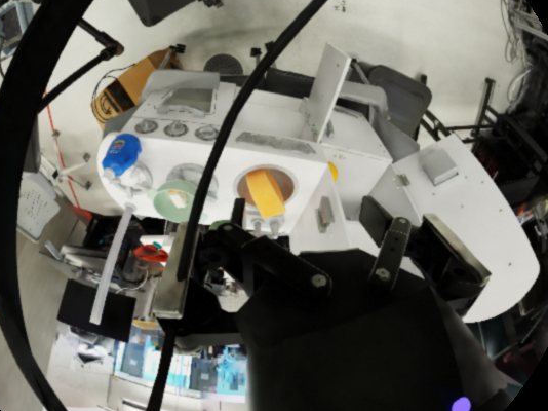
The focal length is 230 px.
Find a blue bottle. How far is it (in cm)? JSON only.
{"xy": [124, 158], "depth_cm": 40.4}
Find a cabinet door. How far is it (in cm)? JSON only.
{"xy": [335, 72], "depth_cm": 47.6}
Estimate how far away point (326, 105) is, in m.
0.521
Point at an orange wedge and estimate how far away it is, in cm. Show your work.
Pixel: (261, 191)
Endpoints: (256, 169), (274, 215)
Apparent size = √((274 − 256)² + (215 − 169)²) = 49 px
Real size ≈ 11.8 cm
Distance = focal length × real size ÷ apparent size = 230 × 11.8 ÷ 49 = 55.4 cm
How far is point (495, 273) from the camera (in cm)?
27.3
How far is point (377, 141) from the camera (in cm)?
66.4
